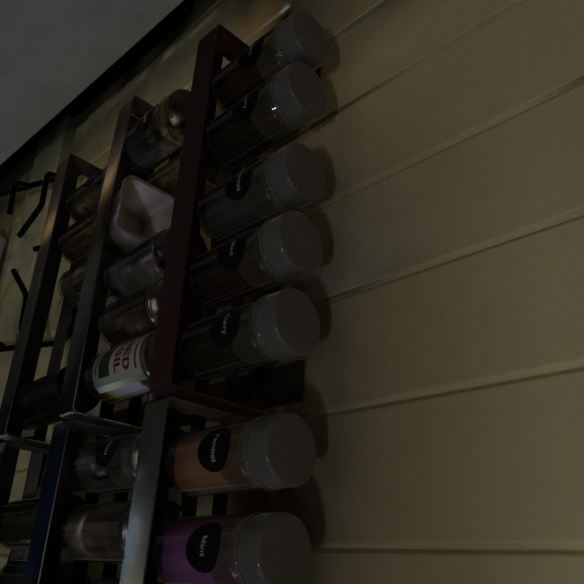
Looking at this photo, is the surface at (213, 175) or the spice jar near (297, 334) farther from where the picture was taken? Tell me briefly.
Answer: I'd go with the surface at (213, 175).
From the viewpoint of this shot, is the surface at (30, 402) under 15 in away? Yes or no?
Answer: no
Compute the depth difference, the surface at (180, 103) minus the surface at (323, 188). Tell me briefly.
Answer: Estimated 4.5 in.
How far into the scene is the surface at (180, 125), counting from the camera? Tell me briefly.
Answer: Estimated at 22.0 in.
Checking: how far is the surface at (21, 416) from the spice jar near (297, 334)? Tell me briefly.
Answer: It's about 12.8 in.
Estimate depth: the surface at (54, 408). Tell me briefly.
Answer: 21.3 in or so.
